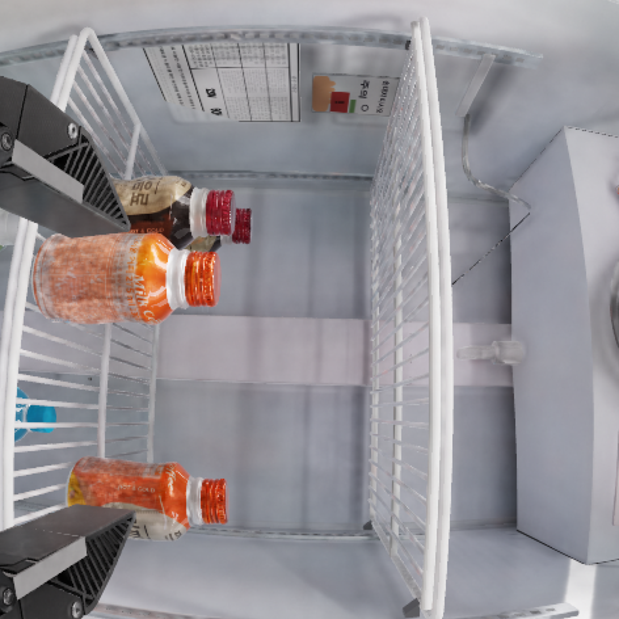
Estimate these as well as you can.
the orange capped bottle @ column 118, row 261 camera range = 0.311 meters
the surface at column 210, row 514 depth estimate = 0.369 meters
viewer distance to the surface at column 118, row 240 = 0.322 meters
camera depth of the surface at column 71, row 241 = 0.318 meters
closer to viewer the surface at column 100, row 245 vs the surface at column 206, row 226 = the surface at column 100, row 245
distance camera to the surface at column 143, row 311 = 0.319 meters
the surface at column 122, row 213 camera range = 0.169 meters
